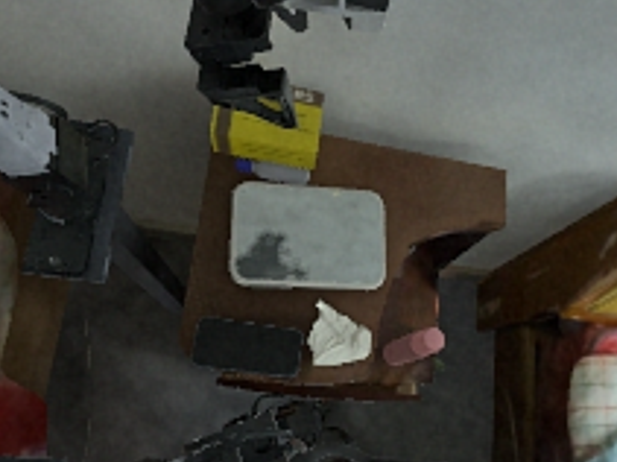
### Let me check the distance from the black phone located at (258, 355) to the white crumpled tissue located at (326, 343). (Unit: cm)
9.6 cm

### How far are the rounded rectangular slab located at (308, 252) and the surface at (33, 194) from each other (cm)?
32.8 cm

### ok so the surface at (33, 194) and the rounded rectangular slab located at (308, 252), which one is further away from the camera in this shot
the rounded rectangular slab located at (308, 252)

